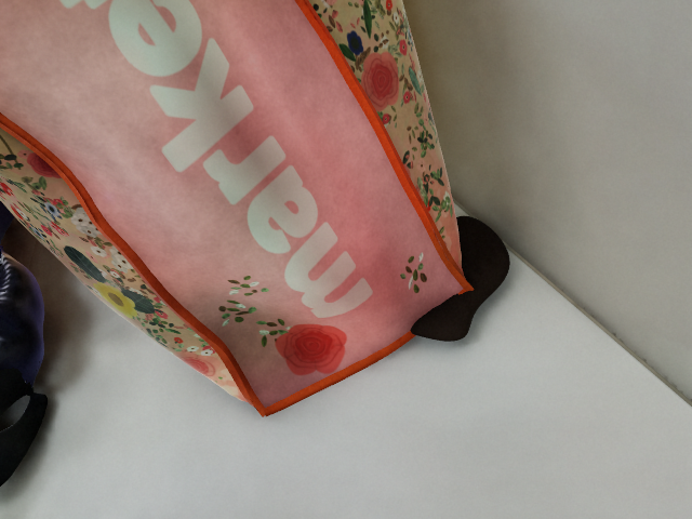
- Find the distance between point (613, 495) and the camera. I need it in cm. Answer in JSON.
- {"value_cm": 45.3}
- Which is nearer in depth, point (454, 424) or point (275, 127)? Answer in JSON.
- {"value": "point (275, 127)"}
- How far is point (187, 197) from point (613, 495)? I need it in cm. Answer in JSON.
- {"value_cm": 32.8}
